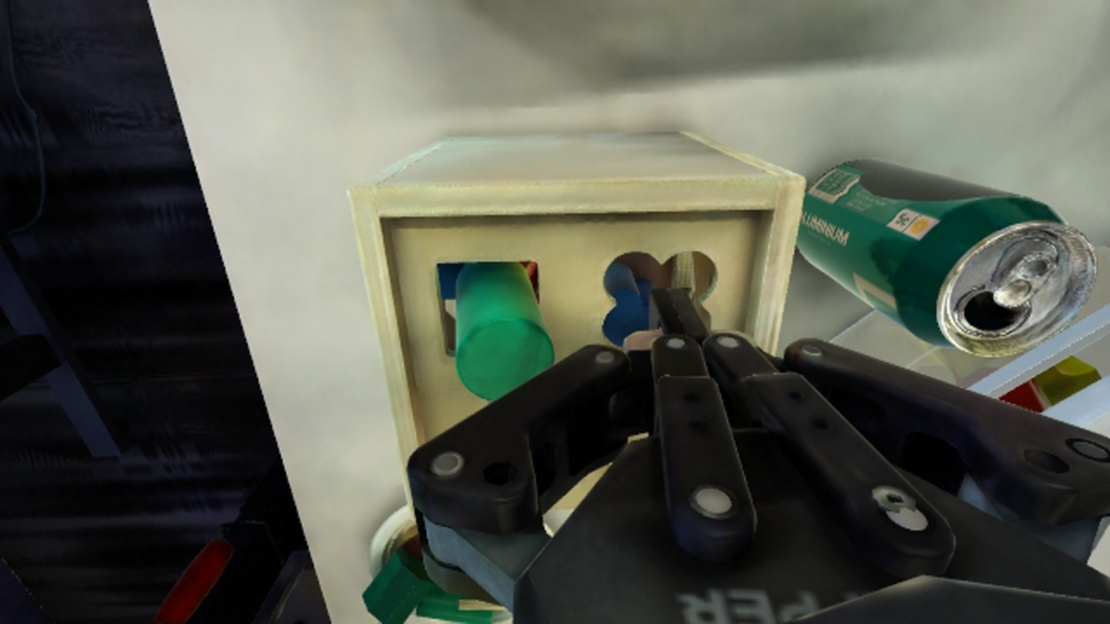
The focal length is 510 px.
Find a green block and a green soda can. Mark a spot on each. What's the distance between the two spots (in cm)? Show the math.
Green block: pixel (391, 600), depth ≈ 37.1 cm
Green soda can: pixel (923, 253), depth ≈ 19.2 cm
Offset in the image plane ≈ 34.8 cm
Depth offset = 37.1 - 19.2 = 17.9 cm
Total distance = √(offset in the image plane² + depth offset²) = √(34.8² + 17.9²) = 39.1 cm
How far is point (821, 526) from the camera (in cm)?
7.6
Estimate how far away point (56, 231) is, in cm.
107.9
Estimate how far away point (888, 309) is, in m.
0.215
